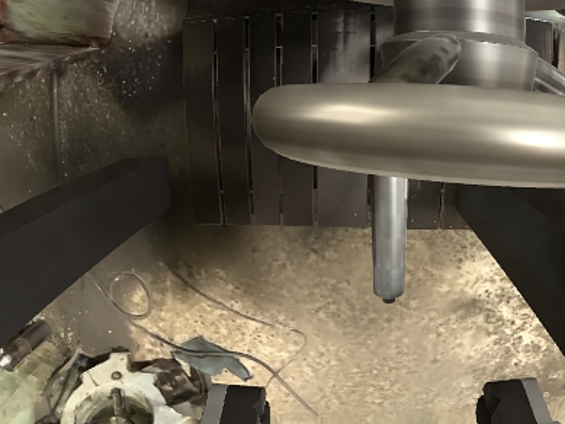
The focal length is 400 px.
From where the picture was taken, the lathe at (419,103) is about 0.06m away.
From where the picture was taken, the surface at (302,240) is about 1.07m away.
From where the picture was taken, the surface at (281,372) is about 1.23m away.
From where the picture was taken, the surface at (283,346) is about 1.19m away.
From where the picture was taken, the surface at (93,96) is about 1.05m away.
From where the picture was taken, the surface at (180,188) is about 1.08m away.
